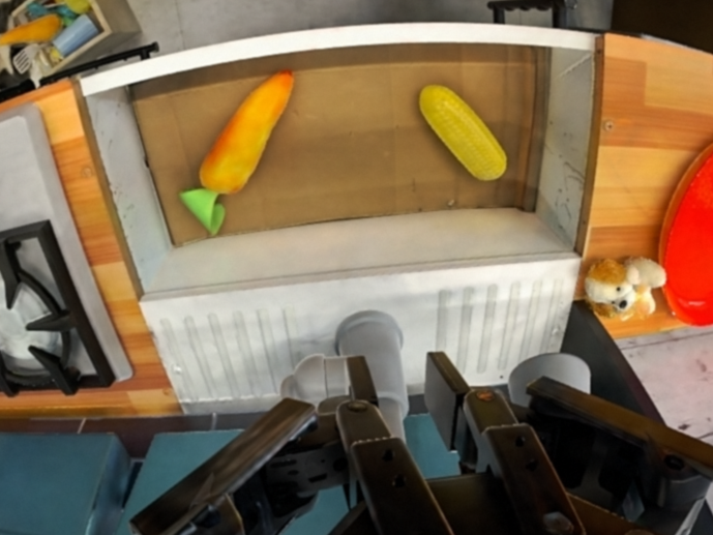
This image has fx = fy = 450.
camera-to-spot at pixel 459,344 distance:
34.0 centimetres
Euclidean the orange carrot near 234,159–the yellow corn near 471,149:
17.6 centimetres
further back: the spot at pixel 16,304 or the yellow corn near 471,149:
the yellow corn near 471,149
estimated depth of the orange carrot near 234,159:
31.3 centimetres
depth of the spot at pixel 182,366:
32.8 centimetres
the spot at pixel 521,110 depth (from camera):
34.6 centimetres
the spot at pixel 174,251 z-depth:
36.4 centimetres
